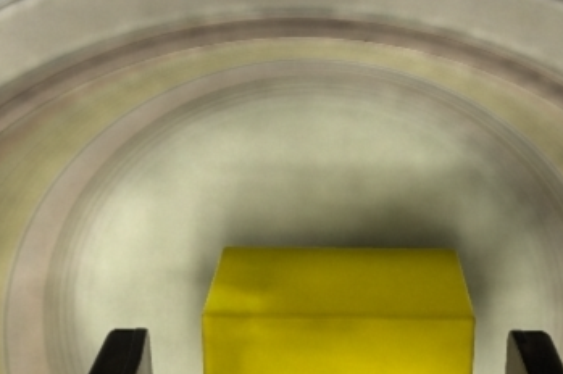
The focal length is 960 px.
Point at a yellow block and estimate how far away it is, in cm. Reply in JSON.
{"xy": [336, 363], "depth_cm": 15.4}
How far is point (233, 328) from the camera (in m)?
0.15
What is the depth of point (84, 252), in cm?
17.9
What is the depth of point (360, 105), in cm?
17.2
